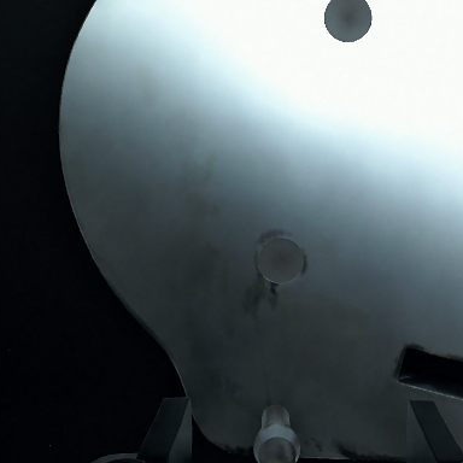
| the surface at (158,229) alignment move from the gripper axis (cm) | 4 left; 5 up |
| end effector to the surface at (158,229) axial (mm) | 13 |
